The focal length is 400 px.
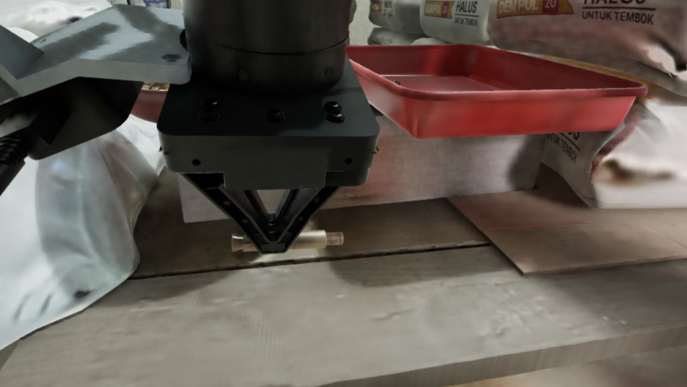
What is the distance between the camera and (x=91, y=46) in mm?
125

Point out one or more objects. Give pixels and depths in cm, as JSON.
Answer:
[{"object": "loose bolt", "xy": [307, 236], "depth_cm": 21.6}, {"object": "red tray", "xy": [508, 104], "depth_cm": 32.5}]

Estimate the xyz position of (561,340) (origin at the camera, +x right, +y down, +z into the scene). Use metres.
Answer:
(0.151, 0.102, 0.275)

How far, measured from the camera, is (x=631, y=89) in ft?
1.12

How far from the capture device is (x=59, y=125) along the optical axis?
0.13 metres

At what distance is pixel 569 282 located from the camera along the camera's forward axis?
1.096 feet

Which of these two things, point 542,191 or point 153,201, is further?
point 542,191

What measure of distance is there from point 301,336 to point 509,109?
24.2cm

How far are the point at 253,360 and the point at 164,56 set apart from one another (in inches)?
7.64

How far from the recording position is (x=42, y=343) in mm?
258

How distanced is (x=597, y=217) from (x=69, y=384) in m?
0.48

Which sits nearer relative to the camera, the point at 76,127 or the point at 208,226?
the point at 76,127

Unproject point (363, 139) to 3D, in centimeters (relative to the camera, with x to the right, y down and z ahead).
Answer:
(0.6, -1.6, 12.0)

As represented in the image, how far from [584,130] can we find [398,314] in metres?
0.25

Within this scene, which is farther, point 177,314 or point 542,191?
point 542,191

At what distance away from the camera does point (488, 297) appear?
314 millimetres

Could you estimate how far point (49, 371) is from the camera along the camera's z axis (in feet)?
0.79

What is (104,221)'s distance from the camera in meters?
0.33
